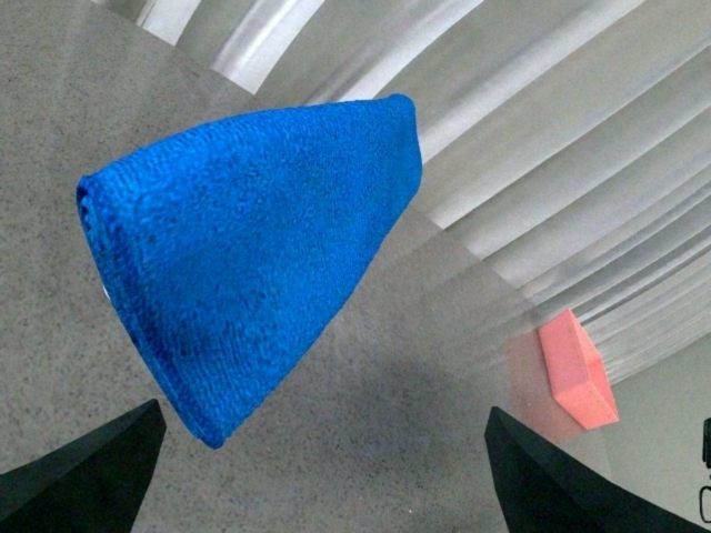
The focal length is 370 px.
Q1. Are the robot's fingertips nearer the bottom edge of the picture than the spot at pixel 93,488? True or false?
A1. false

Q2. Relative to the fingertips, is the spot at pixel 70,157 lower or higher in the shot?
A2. higher

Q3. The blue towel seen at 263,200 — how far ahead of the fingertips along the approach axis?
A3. approximately 61 millimeters

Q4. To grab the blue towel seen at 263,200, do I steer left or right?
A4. left

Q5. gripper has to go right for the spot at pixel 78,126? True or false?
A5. false

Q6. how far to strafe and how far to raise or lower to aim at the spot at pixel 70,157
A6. left: 219 millimeters and up: 79 millimeters

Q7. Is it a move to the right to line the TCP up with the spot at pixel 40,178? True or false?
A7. false

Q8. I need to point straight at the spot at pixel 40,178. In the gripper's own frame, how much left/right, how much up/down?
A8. left: 224 millimeters and up: 66 millimeters

